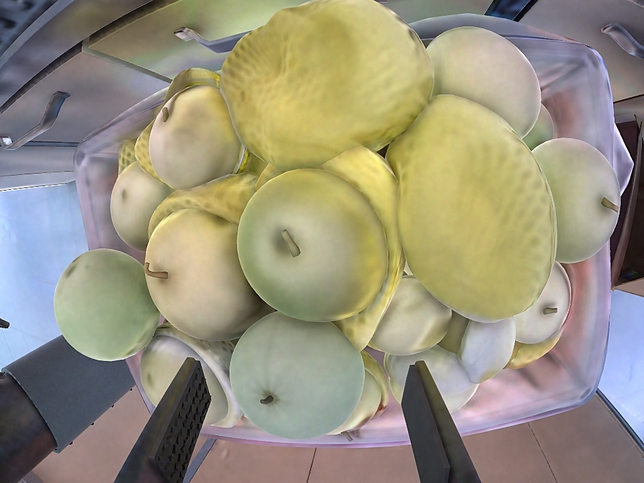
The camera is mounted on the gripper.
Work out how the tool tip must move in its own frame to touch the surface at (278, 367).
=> Left: 2.0 cm, down: 3.7 cm, forward: 5.2 cm.
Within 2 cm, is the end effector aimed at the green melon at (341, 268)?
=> Nope.
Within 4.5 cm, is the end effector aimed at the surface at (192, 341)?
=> Nope.
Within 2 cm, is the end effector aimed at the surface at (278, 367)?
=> Nope.
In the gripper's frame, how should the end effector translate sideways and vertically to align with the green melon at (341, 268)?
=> Right: 1.7 cm, up: 3.0 cm.
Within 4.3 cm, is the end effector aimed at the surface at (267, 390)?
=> Nope.
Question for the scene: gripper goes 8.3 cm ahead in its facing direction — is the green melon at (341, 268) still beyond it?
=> Nope.
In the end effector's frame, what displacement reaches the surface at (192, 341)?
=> Left: 9.6 cm, down: 5.4 cm, forward: 9.4 cm.
